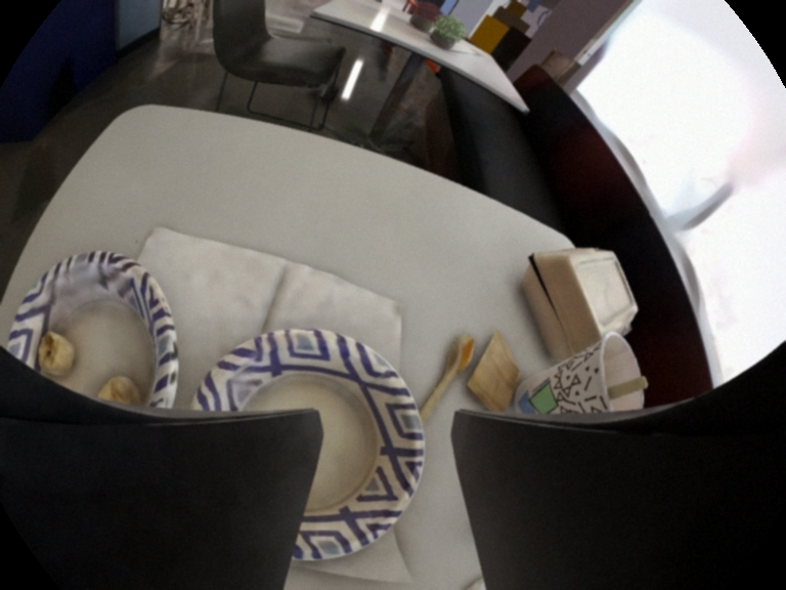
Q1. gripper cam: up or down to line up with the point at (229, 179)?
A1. Up.

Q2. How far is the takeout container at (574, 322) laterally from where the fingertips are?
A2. Right: 0.201 metres.

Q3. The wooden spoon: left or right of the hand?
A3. Right.

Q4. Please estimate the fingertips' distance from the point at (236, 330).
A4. 0.163 metres.

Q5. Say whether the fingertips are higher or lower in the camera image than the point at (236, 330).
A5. Lower.

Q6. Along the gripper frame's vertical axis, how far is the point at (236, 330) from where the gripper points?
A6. Down: 0.036 metres.

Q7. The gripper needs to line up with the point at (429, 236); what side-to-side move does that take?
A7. Right: 0.042 metres.

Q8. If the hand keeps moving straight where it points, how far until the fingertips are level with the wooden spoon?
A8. 0.176 metres.

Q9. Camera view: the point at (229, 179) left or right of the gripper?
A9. Left.

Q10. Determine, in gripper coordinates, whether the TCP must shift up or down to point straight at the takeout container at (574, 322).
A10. Down.

